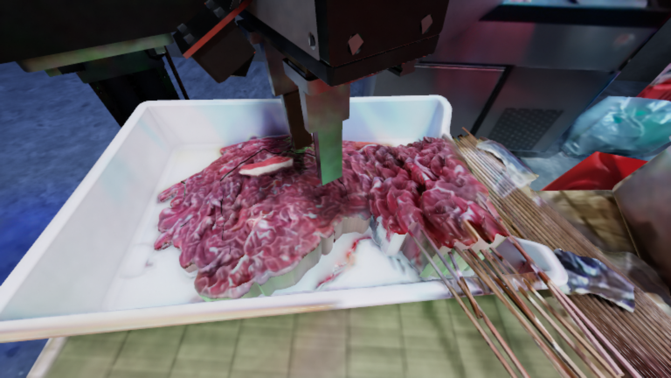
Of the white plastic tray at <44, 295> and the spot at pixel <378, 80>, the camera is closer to the white plastic tray at <44, 295>.
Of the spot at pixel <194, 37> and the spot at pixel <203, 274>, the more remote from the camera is the spot at pixel <203, 274>.
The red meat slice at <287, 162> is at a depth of 28 cm.
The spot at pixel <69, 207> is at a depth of 21 cm.
